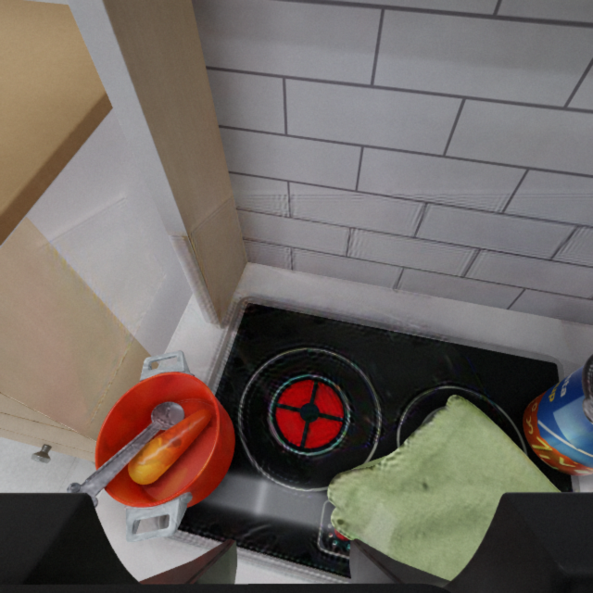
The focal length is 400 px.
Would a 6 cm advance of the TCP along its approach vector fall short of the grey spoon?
yep
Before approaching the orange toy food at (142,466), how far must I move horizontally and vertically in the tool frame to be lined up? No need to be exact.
To center the orange toy food at (142,466) on the tool axis, the gripper moves 10 cm to the left and 6 cm down.
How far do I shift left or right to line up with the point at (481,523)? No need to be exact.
The lateral shift required before the jaws line up with the point at (481,523) is 12 cm to the right.
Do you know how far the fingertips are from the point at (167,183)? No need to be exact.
From the end effector fingertips to the point at (167,183) it is 18 cm.
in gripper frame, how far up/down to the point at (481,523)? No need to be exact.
The TCP, moving up or down in the gripper frame to center on the point at (481,523), needs to go 8 cm down.
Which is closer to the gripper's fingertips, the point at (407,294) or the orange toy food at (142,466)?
Among the point at (407,294) and the orange toy food, the end effector's fingertips are closer to the orange toy food.
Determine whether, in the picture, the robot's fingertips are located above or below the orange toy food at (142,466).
The robot's fingertips appear below the orange toy food at (142,466) in the picture.
